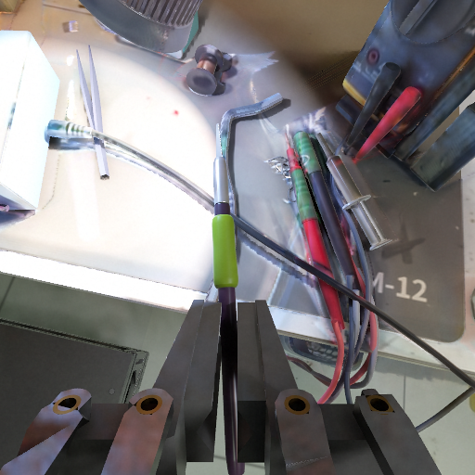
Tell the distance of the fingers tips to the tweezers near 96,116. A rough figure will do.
8 inches.

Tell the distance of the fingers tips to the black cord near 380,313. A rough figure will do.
5 inches.

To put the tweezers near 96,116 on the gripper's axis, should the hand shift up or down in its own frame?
Up.

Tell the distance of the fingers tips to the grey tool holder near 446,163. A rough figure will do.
8 inches.

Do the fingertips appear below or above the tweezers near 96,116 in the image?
Below.

